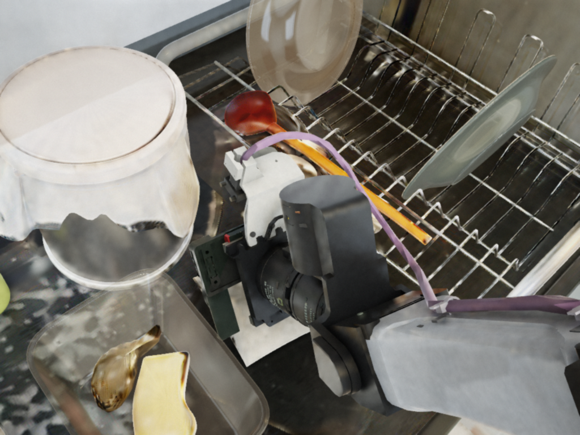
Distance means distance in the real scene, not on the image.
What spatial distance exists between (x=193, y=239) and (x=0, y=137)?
248 millimetres

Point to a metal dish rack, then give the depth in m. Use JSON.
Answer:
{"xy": [568, 241], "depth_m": 0.548}

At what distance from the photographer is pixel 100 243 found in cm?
56.0

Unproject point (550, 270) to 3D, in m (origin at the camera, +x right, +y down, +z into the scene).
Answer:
(0.239, 0.049, 0.527)

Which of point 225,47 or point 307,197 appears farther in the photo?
point 225,47

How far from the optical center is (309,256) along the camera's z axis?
0.414 meters

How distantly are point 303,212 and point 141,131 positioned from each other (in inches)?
7.55

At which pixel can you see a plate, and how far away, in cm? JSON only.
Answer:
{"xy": [464, 149], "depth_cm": 57.7}

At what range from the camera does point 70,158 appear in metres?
0.482

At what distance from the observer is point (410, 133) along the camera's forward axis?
77.7cm

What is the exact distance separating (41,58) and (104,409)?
1.121ft

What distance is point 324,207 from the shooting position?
0.384 metres

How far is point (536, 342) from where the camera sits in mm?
225

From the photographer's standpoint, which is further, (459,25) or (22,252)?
(459,25)

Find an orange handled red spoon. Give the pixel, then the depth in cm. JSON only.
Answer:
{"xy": [255, 104], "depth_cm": 67.1}

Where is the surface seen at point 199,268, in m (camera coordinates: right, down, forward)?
(-0.078, 0.044, 0.495)

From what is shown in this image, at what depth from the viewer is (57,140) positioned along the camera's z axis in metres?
0.491

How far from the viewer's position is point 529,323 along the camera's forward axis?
24.2cm

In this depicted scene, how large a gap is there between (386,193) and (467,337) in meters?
0.367

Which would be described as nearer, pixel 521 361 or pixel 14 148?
pixel 521 361

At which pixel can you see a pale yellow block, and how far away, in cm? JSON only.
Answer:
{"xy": [163, 406], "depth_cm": 52.9}
